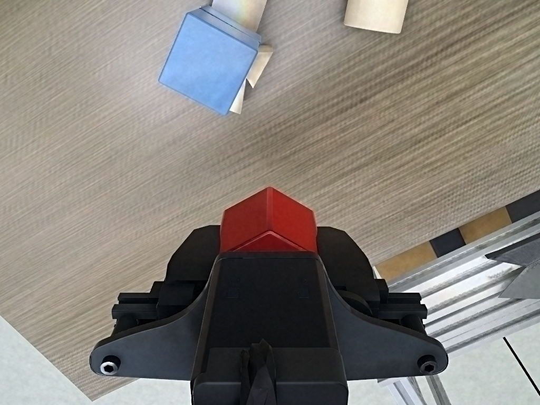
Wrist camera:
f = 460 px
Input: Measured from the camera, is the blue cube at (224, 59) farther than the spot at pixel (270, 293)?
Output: yes
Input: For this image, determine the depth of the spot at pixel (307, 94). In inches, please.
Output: approx. 11.0 in
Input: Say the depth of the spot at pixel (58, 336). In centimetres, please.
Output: approx. 35.4 cm
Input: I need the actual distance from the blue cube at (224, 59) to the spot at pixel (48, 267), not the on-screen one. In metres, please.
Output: approx. 0.227 m
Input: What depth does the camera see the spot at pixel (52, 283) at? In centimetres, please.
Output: approx. 33.4 cm
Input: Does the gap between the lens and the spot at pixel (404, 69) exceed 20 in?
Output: no
